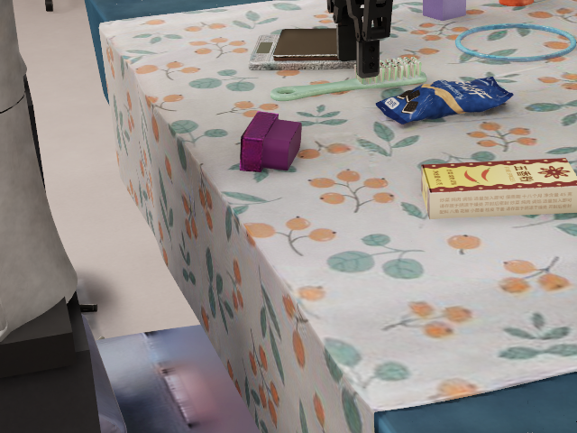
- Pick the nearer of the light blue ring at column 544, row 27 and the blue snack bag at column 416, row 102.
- the blue snack bag
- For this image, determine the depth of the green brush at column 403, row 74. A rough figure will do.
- approximately 121 centimetres
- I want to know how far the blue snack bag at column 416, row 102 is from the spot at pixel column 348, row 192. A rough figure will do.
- approximately 17 centimetres
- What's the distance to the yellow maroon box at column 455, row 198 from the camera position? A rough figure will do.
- approximately 91 centimetres
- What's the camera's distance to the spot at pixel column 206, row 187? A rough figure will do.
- approximately 102 centimetres
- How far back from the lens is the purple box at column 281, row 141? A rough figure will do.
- approximately 100 centimetres
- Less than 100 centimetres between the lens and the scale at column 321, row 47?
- no
